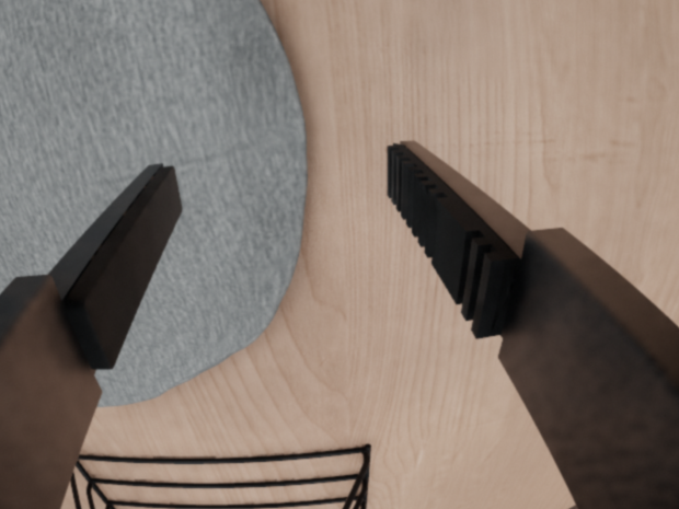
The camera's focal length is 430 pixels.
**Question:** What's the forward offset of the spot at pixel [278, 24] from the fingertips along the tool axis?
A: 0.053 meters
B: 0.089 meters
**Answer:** A

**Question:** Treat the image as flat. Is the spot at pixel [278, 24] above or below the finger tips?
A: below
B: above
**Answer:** B

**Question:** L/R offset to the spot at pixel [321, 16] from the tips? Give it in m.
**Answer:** 0.014 meters to the right

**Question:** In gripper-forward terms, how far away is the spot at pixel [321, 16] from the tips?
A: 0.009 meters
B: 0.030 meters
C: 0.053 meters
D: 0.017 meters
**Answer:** C

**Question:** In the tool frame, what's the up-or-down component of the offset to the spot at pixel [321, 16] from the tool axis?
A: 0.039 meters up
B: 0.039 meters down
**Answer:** A

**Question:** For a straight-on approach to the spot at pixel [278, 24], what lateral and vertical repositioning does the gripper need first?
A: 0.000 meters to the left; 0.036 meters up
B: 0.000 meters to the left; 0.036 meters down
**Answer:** A

